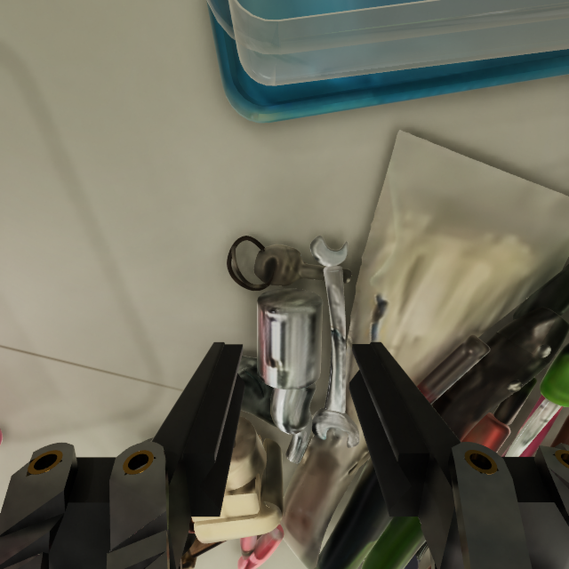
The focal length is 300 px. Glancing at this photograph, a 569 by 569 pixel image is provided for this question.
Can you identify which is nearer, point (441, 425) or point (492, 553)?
point (492, 553)

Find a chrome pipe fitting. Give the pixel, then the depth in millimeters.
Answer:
(297, 308), 131 millimeters

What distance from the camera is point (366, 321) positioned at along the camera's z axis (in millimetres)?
154

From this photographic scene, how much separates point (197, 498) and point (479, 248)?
5.84 inches

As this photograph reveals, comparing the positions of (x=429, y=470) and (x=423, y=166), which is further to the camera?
(x=423, y=166)

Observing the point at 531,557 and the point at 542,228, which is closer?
the point at 531,557

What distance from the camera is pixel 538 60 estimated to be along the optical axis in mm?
122

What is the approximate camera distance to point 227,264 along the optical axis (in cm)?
15.2

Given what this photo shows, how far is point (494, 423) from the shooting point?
0.556 ft

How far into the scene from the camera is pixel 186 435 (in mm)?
78

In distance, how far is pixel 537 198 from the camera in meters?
0.140

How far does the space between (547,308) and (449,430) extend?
125mm

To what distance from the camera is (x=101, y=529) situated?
0.208 ft

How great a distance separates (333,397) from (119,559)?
5.21 inches

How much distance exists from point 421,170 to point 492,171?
31mm

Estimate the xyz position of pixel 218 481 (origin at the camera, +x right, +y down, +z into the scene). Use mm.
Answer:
(-18, 55, 84)

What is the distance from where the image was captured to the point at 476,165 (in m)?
0.134

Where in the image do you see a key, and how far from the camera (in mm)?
[272, 262], 151 mm

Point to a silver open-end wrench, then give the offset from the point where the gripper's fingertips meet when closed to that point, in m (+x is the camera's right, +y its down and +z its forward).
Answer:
(337,375), offset (0.023, 0.016, 0.036)

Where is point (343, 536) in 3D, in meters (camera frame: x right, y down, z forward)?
(0.034, 0.147, 0.177)
